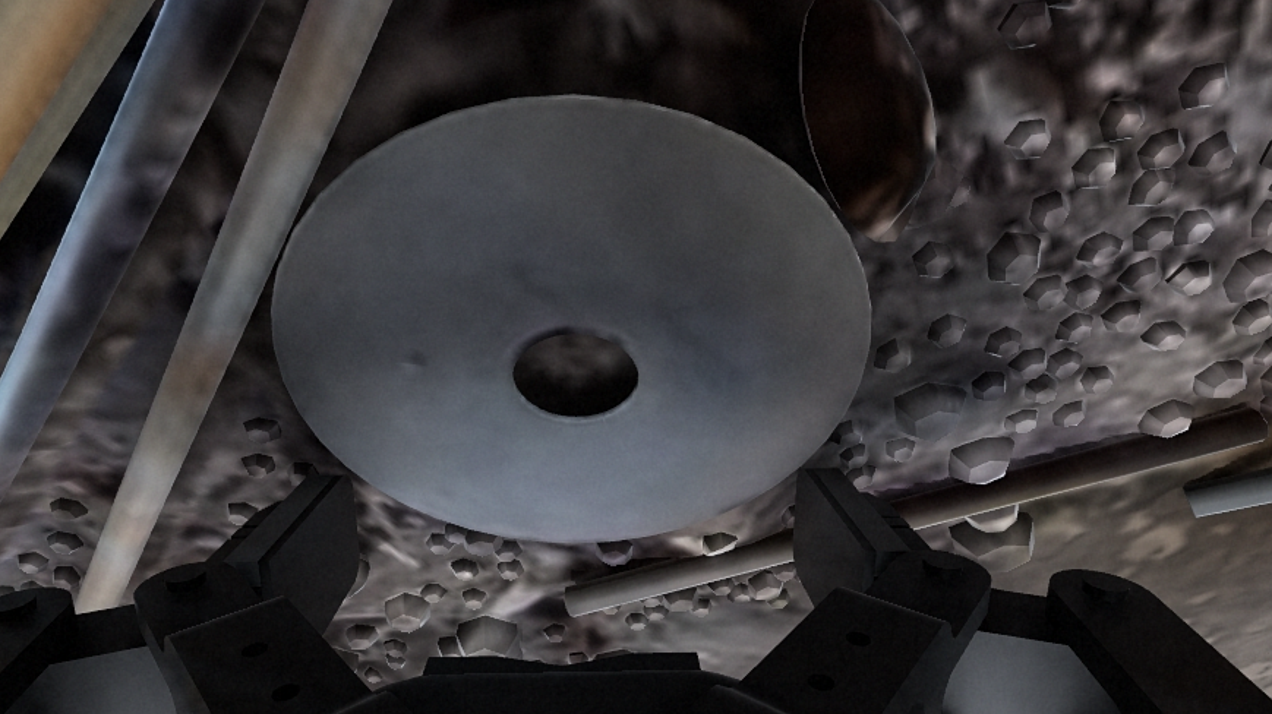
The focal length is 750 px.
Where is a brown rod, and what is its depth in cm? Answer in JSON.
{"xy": [1222, 432], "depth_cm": 14.4}
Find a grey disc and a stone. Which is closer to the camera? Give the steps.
Grey disc: pixel (403, 348), depth ≈ 11.6 cm
Stone: pixel (889, 101), depth ≈ 9.1 cm
Depths: 9.1 < 11.6
Closer to the camera: stone
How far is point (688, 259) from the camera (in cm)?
10.5
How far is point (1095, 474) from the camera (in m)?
0.148
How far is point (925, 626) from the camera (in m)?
0.079
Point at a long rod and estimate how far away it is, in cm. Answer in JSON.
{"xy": [356, 19], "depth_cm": 8.3}
